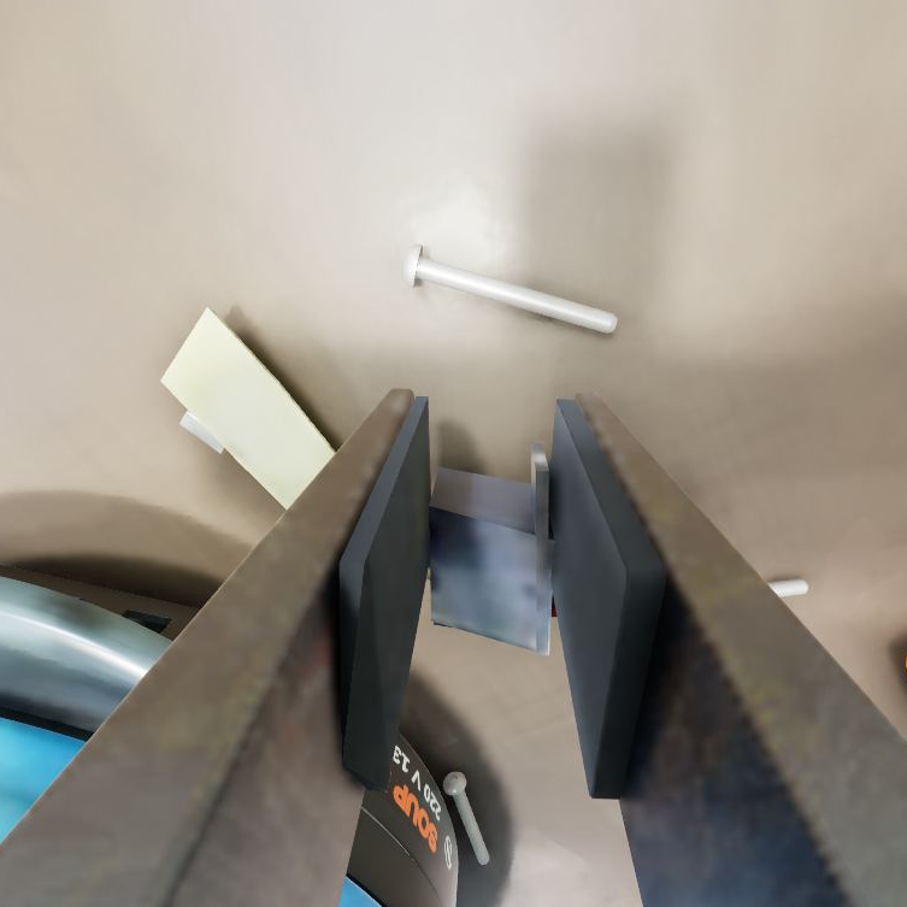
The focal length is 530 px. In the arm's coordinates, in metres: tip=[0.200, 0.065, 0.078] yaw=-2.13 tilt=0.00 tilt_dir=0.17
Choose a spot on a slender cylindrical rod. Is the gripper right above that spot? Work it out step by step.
Slender cylindrical rod: pixel (535, 302)
Where the gripper would land: (491, 432)
Offset right in the image: about 0.007 m
Offset up in the image: about 0.026 m
Image right, in the arm's axes = (cos(yaw), sin(yaw)) = (cos(-2.13), sin(-2.13)) = (-0.531, -0.848)
Image up, in the arm's axes = (-sin(yaw), cos(yaw)) = (0.848, -0.531)
Move = offset right * image right + offset up * image up = 0.007 * (-0.531, -0.848) + 0.026 * (0.848, -0.531) = (0.018, -0.020) m
Goal = tip + move = (0.200, 0.065) + (0.018, -0.020) = (0.218, 0.045) m
Distance to move = sqrt(0.018^2 + (-0.020)^2) = 0.027 m
Lined up (within 0.02 m)? 0.027 >= 0.02, so no
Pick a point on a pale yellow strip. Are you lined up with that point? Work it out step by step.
Pale yellow strip: pixel (240, 400)
Where the gripper would land: (491, 432)
Offset right in the image: about -0.051 m
Offset up in the image: about 0.007 m
Image right, in the arm's axes = (cos(yaw), sin(yaw)) = (cos(-2.13), sin(-2.13)) = (-0.531, -0.848)
Image up, in the arm's axes = (-sin(yaw), cos(yaw)) = (0.848, -0.531)
Move = offset right * image right + offset up * image up = -0.051 * (-0.531, -0.848) + 0.007 * (0.848, -0.531) = (0.033, 0.040) m
Goal = tip + move = (0.200, 0.065) + (0.033, 0.040) = (0.233, 0.105) m
Distance to move = sqrt(0.033^2 + 0.040^2) = 0.052 m
Lined up (within 0.02 m)? 0.052 >= 0.02, so no
